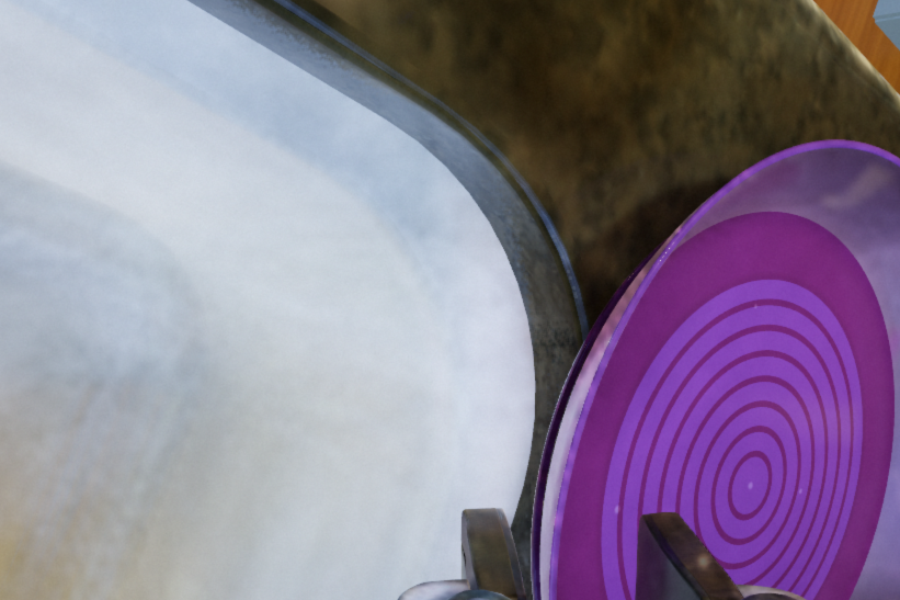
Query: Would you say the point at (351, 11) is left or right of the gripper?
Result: left
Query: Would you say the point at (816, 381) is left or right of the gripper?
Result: right
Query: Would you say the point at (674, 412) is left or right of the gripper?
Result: right
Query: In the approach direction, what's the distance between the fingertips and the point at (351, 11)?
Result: 1.4 centimeters
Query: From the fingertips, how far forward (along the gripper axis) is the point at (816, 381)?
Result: 9.0 centimeters
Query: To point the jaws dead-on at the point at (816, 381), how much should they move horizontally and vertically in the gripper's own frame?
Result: 9.1 centimeters to the right; 1.3 centimeters up
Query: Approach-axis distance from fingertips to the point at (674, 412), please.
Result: 5.7 centimeters
